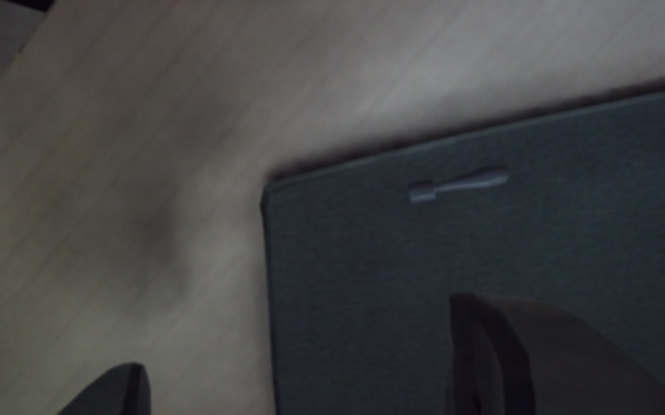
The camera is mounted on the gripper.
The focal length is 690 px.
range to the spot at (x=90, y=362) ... 130 mm
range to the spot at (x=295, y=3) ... 100 mm
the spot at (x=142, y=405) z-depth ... 97 mm
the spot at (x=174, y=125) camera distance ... 109 mm
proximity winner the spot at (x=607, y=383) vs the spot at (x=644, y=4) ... the spot at (x=607, y=383)
